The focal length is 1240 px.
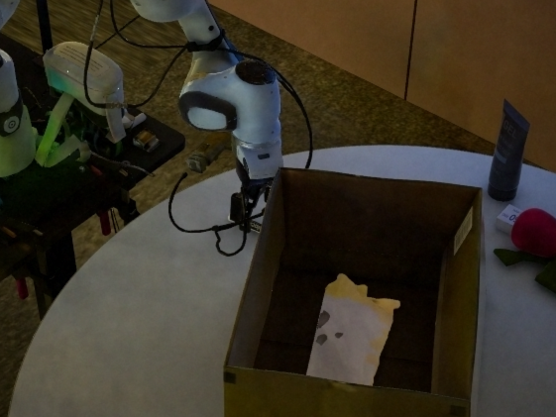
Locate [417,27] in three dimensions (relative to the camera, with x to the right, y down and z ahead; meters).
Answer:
(0.413, -0.536, 3.656)

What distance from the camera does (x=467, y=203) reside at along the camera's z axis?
2114 mm

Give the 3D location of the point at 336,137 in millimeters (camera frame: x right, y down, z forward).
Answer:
(176, -215, 3723)

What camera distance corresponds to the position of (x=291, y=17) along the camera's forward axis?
3.992 meters

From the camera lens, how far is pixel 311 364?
211.0 centimetres

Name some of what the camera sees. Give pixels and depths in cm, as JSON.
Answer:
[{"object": "dark toiletry container", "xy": [506, 178], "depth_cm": 241.2}, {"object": "red rounded blob", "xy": [527, 228], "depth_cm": 231.4}, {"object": "white rounded casing", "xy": [65, 73], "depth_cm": 236.4}]

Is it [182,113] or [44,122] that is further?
[44,122]

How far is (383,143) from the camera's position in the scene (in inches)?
145.91

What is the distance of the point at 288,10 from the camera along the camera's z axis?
3.983 meters

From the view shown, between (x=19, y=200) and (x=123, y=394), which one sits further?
(x=19, y=200)

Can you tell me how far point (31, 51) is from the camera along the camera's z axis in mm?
2770

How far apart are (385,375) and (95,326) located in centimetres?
52.0

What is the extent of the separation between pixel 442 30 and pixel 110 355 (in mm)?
1811

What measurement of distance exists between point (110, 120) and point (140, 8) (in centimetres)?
41.0

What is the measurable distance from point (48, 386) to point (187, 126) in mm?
1742

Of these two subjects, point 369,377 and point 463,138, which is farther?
point 463,138

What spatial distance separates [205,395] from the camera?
82.36 inches

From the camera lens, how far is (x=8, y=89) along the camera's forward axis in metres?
2.278
